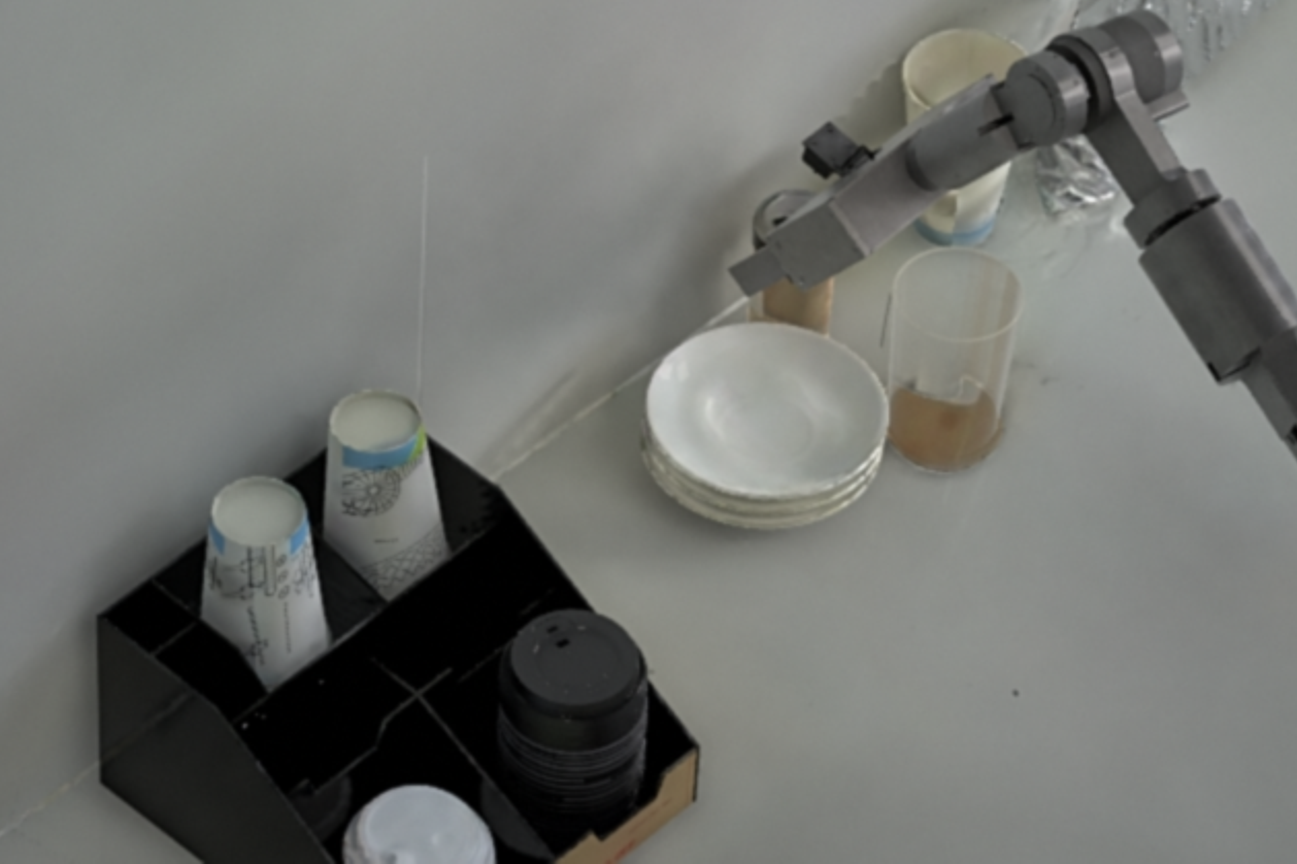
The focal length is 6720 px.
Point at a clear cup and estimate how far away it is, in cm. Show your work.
Position in the image: (951, 370)
Endpoints: (926, 469), (965, 247)
Apparent size = √((965 − 926)² + (469 − 247)²) = 225 px
Actual size ≈ 14.9 cm
Distance from the camera = focal length × actual size ÷ apparent size = 6720 × 14.9 ÷ 225 = 445.0 cm
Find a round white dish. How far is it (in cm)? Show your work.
Position in the image: (716, 394)
Endpoints: (645, 410), (888, 410)
Apparent size = 888 − 645 = 243 px
Actual size ≈ 15.9 cm
Distance from the camera = focal length × actual size ÷ apparent size = 6720 × 15.9 ÷ 243 = 439.7 cm
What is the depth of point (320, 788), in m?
4.09
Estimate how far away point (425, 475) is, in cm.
416.1
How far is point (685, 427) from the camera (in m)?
4.38
